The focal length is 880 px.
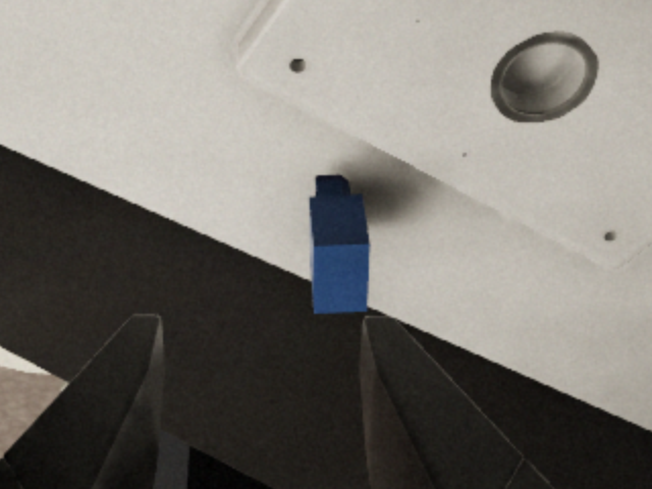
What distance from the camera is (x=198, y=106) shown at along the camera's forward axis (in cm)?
19.1

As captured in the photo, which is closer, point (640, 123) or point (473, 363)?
point (640, 123)

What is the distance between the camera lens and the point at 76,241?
0.225 m

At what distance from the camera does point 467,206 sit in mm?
217

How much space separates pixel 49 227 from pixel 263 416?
0.100 metres

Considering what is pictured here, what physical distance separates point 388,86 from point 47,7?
71 millimetres

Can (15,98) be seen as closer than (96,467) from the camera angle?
No

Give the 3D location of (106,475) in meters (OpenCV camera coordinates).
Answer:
(-0.023, 0.024, 0.093)

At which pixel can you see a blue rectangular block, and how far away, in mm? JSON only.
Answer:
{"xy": [335, 229], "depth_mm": 190}

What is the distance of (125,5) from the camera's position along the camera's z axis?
0.565 ft

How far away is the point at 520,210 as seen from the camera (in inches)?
8.18

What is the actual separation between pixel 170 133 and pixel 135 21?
1.14 inches

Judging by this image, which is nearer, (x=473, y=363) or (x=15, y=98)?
(x=15, y=98)

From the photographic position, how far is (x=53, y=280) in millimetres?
234

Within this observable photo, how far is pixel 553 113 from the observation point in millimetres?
189

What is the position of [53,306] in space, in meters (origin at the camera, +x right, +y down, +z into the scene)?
(-0.076, 0.017, 0.241)

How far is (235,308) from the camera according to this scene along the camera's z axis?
24.7 cm
